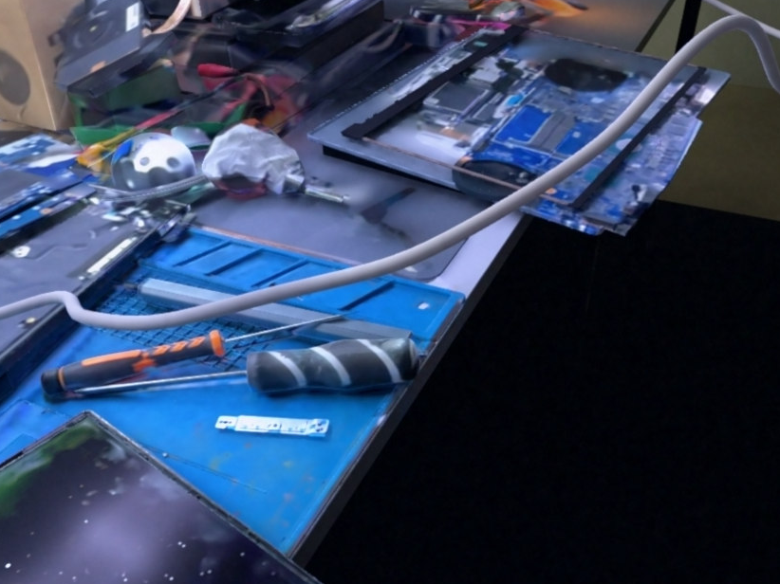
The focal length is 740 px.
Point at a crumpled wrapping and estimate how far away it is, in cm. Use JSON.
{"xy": [245, 148], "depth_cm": 56.8}
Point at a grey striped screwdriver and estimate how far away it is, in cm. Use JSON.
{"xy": [306, 372], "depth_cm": 38.6}
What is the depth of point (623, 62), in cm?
74.0
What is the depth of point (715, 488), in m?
1.31
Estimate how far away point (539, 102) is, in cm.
66.2
